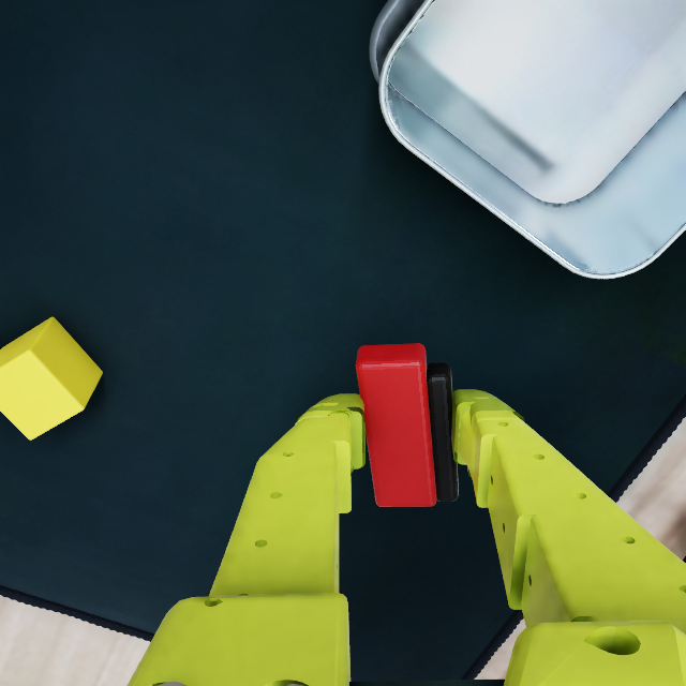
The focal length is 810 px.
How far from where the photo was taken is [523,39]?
166 millimetres

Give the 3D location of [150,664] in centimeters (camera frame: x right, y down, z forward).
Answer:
(-1.6, 2.7, 6.9)

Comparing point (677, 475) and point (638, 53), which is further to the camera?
point (677, 475)

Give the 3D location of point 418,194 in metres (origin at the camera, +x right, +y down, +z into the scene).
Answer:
(0.017, -0.034, 0.187)

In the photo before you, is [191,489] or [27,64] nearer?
[27,64]

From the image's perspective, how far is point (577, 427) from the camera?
218mm

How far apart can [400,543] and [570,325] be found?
0.273 ft

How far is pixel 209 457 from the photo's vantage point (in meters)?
0.224

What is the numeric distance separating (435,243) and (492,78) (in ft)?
0.132

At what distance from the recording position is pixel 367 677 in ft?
0.876

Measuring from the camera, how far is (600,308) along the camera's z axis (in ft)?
0.659

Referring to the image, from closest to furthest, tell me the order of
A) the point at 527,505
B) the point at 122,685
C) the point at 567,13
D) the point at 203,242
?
the point at 527,505, the point at 567,13, the point at 203,242, the point at 122,685

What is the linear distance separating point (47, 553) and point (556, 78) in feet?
0.630

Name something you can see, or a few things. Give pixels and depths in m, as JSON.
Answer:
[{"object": "yellow cube", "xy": [36, 389], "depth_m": 0.193}, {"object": "red block", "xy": [409, 393], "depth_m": 0.134}]

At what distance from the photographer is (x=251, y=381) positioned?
0.696 feet

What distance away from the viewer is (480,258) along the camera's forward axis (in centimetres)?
19.5

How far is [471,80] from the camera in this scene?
0.170 meters

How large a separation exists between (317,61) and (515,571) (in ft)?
0.376
